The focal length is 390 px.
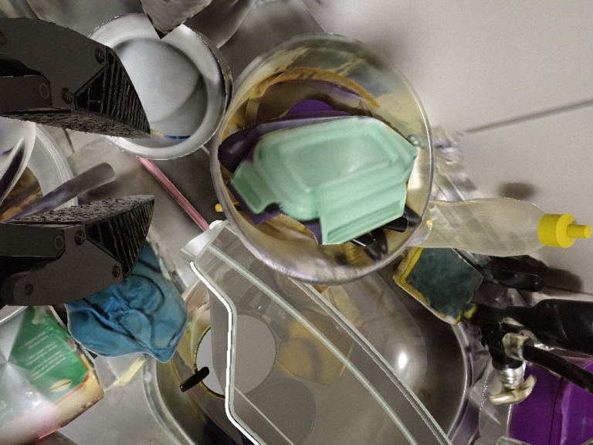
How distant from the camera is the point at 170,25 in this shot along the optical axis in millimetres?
169

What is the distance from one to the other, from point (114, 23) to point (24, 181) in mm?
186

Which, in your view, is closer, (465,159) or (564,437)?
(465,159)

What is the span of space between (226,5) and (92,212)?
223 mm

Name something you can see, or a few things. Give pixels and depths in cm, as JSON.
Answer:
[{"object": "mint green container", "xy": [352, 158], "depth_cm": 37.6}, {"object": "clear plastic bottle", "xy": [442, 226], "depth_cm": 41.2}]

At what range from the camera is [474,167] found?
1.534 ft

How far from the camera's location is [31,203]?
1.143 feet

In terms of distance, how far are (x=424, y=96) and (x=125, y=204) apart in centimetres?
37.3

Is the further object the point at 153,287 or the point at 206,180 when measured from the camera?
the point at 206,180

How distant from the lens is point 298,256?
40.6cm

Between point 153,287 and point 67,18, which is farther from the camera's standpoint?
point 153,287

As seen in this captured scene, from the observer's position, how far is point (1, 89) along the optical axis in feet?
0.308

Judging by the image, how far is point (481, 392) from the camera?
1.926 feet

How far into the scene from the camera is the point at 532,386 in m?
0.481

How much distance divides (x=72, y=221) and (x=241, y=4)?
0.857 ft

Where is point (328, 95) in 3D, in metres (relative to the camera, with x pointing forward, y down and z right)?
(0.454, -0.147, 0.037)

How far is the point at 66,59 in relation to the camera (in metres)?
0.116

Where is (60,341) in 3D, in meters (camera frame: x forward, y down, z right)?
(0.357, 0.108, -0.215)
